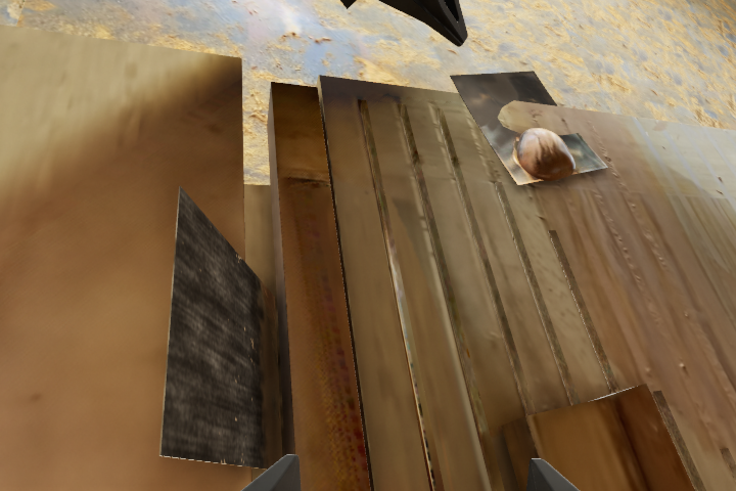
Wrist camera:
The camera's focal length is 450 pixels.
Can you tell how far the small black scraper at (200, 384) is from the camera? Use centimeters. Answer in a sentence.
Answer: The image puts the small black scraper at a depth of 15.5 cm.
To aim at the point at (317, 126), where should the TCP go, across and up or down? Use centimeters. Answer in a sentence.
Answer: The planar move that aligns the end effector with the point at (317, 126) is 6.6 cm to the left and 7.4 cm up.
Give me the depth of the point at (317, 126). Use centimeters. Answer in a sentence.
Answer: The z-distance from the camera to the point at (317, 126) is 29.2 cm.
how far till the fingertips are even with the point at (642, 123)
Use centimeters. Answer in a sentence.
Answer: Along the gripper's pointing direction, the point at (642, 123) lies ahead of the fingertips by 36.1 cm.
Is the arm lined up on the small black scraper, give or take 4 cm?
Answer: No
